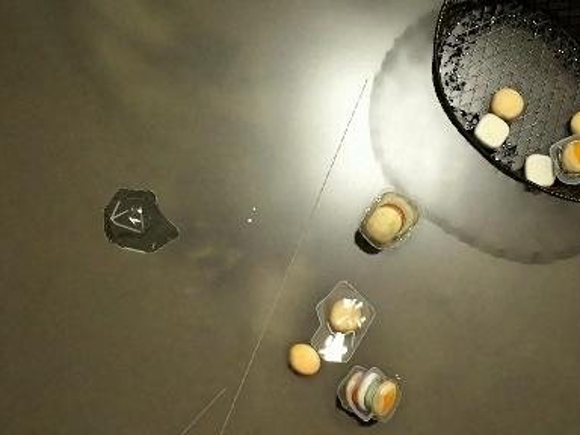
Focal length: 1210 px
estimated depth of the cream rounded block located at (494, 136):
874 mm
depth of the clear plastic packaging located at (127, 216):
831 mm
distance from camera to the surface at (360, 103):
879 mm
